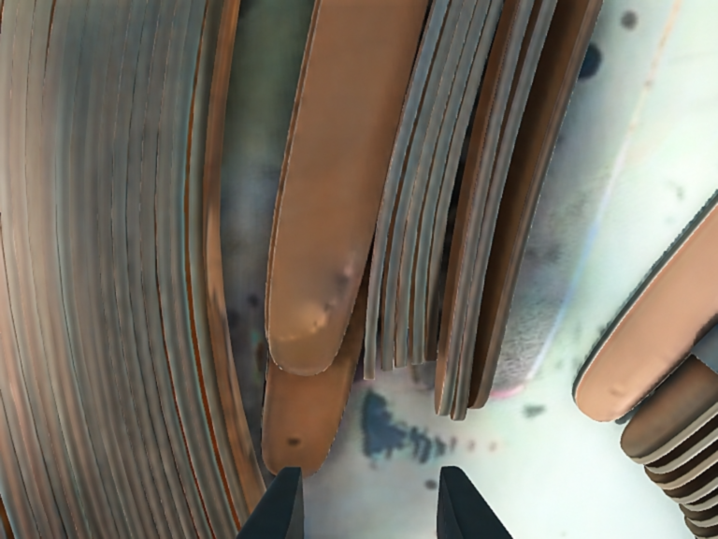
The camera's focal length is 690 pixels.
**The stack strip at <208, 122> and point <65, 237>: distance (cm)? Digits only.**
3.9

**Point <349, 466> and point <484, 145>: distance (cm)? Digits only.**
9.4

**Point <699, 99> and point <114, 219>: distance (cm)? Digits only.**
13.5

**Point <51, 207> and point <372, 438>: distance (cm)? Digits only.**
9.7

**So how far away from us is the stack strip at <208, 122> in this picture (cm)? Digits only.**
14.2

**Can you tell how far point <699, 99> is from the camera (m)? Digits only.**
0.162

